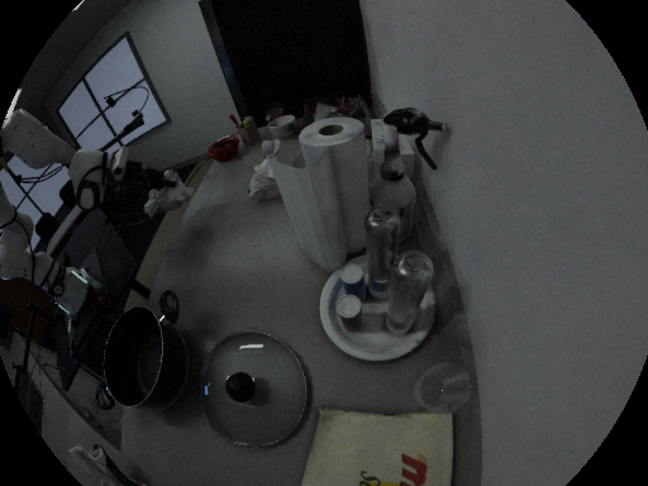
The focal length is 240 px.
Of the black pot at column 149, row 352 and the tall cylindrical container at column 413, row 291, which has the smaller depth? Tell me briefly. It's the tall cylindrical container.
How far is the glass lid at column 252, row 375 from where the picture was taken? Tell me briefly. Somewhere near 38.1 cm.
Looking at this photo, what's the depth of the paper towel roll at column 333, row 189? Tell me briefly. 37.5 cm or so.
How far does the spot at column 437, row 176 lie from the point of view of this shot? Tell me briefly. Close to 39.4 cm.
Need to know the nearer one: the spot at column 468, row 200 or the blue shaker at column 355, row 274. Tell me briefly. The spot at column 468, row 200 is in front.
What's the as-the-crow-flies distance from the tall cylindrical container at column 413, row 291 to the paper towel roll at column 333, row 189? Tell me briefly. That's roughly 20.6 cm.
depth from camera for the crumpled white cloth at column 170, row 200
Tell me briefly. Estimated at 59.8 cm.
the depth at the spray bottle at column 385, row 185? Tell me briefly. Close to 43.5 cm.
